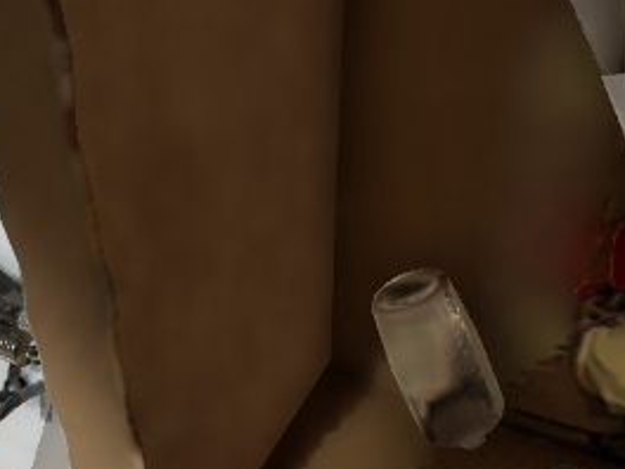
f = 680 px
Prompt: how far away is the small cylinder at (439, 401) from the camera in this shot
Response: Roughly 13cm

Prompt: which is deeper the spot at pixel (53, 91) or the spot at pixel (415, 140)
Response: The spot at pixel (415, 140)

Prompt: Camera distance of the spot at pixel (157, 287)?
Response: Roughly 9cm

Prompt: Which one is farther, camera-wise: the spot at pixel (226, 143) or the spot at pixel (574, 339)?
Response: The spot at pixel (574, 339)

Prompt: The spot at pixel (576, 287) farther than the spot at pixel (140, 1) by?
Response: Roughly 5cm

